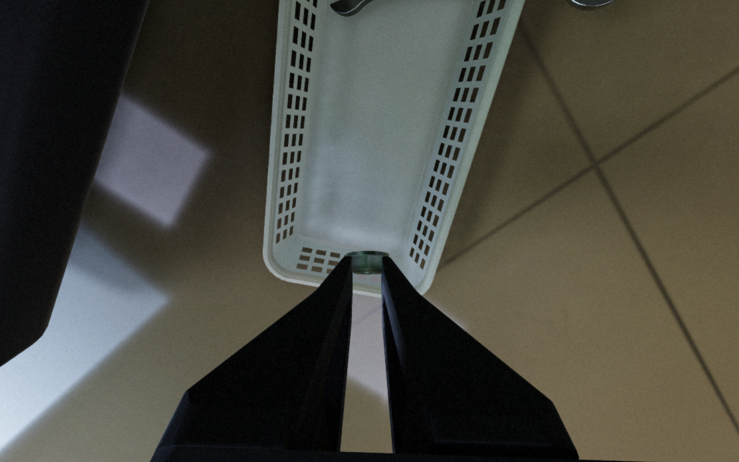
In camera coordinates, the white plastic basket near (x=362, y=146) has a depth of 23.8 centimeters.
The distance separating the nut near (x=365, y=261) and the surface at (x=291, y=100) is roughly 17.1 centimeters.
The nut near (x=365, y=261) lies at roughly 11.0 centimeters from the camera.
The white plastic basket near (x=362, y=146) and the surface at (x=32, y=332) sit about 29.1 centimeters from each other.
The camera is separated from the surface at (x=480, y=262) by 27.9 centimeters.
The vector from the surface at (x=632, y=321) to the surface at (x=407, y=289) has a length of 34.1 centimeters.
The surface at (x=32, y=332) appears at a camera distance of 21.3 centimeters.
